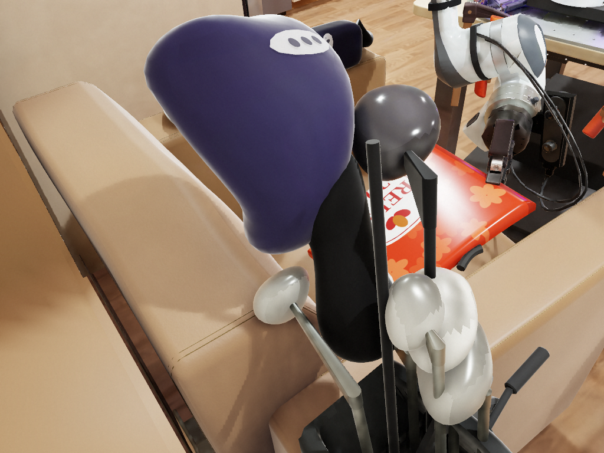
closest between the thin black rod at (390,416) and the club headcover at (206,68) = the club headcover
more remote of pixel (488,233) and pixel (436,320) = pixel (488,233)
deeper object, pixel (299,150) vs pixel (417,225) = pixel (417,225)
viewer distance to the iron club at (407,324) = 15.1 inches
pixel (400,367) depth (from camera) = 19.8 inches
